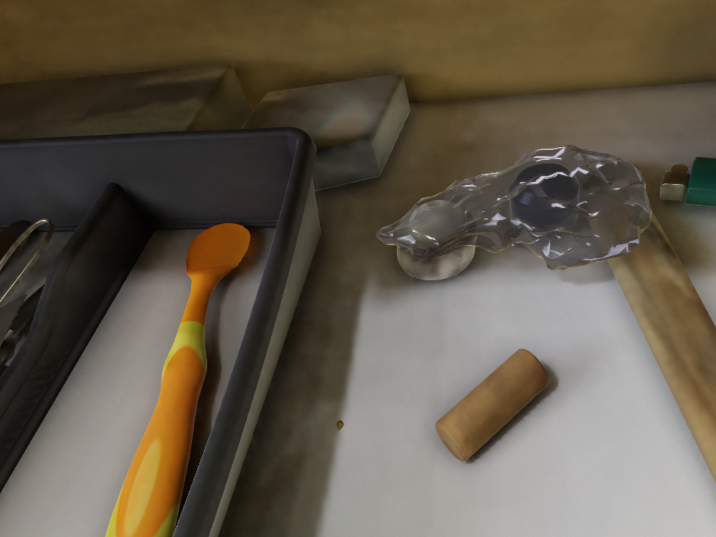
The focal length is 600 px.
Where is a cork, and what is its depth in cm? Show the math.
Pixel: (473, 414)
Edge pixels: (445, 446), (538, 360)
Apparent size = √((538 − 445)² + (446 − 360)²) = 127 px
True size ≈ 4.3 cm
Distance = focal length × true size ÷ apparent size = 600 × 4.3 ÷ 127 = 20.3 cm
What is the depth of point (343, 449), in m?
0.213
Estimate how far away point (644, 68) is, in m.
0.322
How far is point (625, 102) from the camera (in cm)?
32.3
